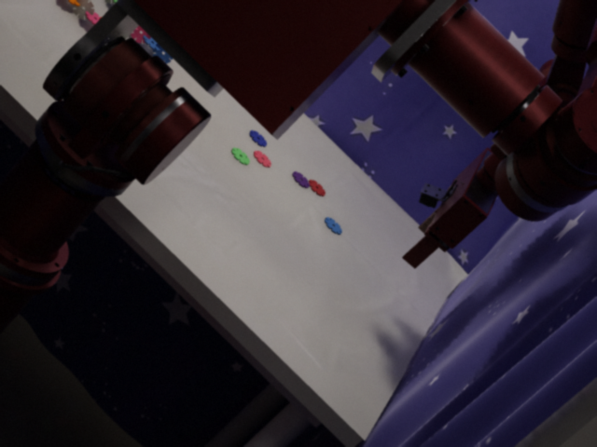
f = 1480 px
* **distance camera to the surface at (307, 27):** 1.53m
* **the surface at (590, 91) distance from viewpoint:** 1.55m
* **the surface at (566, 423) depth from viewpoint:** 1.11m
* **the surface at (481, 166) depth estimate:** 1.99m
* **est. distance the surface at (590, 91) to the surface at (99, 66):** 0.52m
